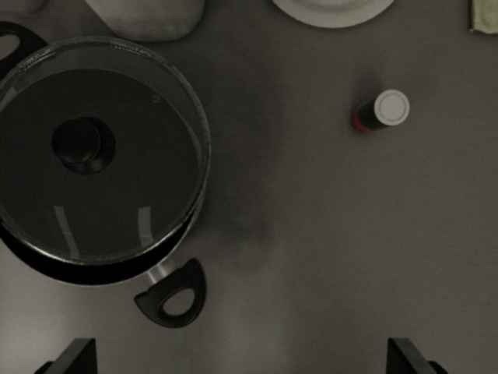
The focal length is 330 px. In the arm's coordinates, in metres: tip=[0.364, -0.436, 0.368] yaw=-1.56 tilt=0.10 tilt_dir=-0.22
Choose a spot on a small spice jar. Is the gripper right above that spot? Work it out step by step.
Small spice jar: pixel (363, 125)
Spot straight below the gripper: (241, 214)
Error right in the picture: about 0.159 m
Error up in the picture: about 0.120 m
Picture right, in the arm's axes = (cos(yaw), sin(yaw)) = (cos(-1.56), sin(-1.56)) = (0.011, -1.000)
Picture up, in the arm's axes = (-sin(yaw), cos(yaw)) = (1.000, 0.011)
Move = error right * picture right + error up * picture up = 0.159 * (0.011, -1.000) + 0.120 * (1.000, 0.011) = (0.122, -0.158) m
Goal = tip + move = (0.364, -0.436) + (0.122, -0.158) = (0.486, -0.594) m
Distance to move = sqrt(0.122^2 + (-0.158)^2) = 0.200 m
Lined up (within 0.02 m)? 0.200 >= 0.02, so no
